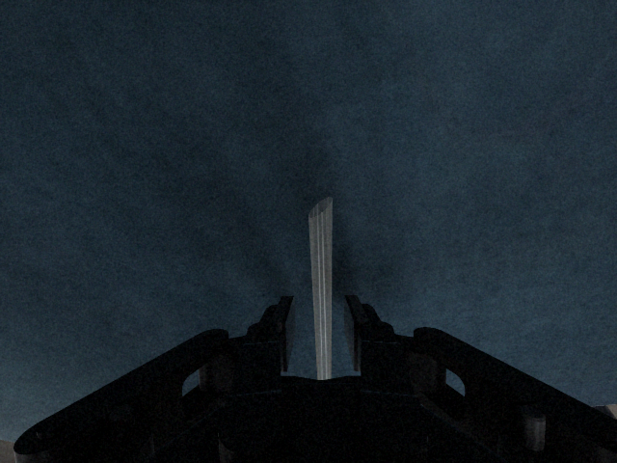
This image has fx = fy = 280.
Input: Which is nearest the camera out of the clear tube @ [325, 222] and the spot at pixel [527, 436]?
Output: The spot at pixel [527, 436], by the look of it.
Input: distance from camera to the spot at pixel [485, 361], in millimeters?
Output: The depth is 84 mm.
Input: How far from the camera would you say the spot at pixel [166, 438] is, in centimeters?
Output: The camera is 8.1 cm from the spot at pixel [166, 438].
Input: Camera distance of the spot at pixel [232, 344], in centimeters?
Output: It's about 10.7 cm away.
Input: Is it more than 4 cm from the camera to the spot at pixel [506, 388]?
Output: yes
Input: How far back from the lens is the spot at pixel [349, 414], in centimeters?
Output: 6.6 cm, roughly.
